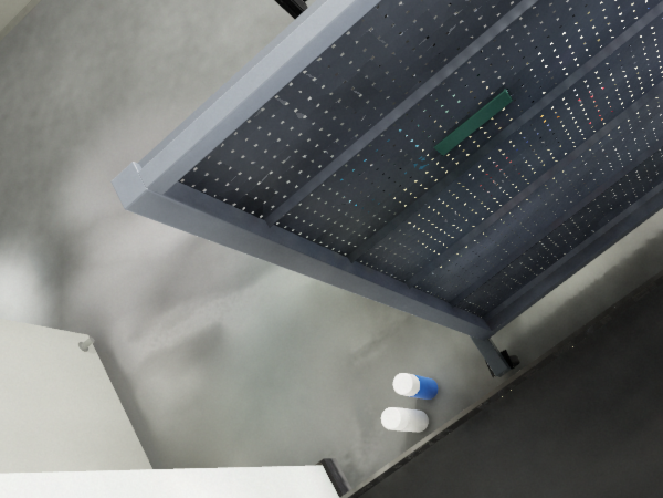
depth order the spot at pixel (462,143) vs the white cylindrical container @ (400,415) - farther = the white cylindrical container @ (400,415)
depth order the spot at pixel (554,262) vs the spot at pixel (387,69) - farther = the spot at pixel (554,262)
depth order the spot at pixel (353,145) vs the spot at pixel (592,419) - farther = the spot at pixel (592,419)
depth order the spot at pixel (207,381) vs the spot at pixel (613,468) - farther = the spot at pixel (207,381)
